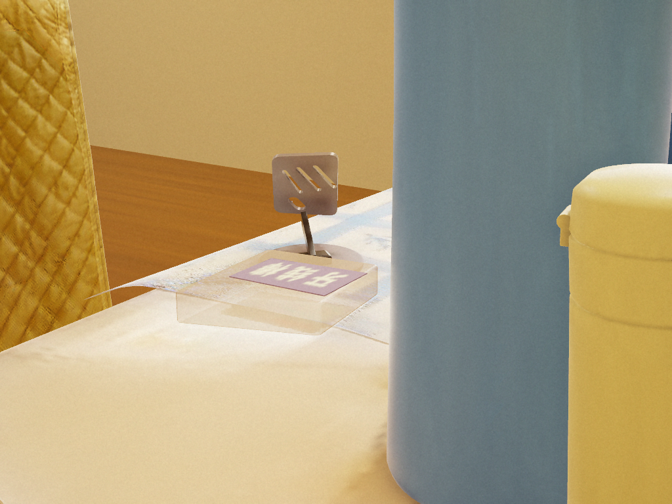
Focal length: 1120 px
I want to know how far the metal stand @ (328, 206) is from the camera.
approximately 36.7 in
I want to know how far the clear box @ (264, 282) is from the camera.
approximately 31.5 in
Who's closer to the camera, the point at (525, 12) or the point at (91, 184)?
the point at (525, 12)
Tell me the distance from the camera to the point at (521, 451).
approximately 20.5 in
Which is nearer to the camera, would you say: the point at (69, 272) or the point at (533, 393)?
the point at (533, 393)
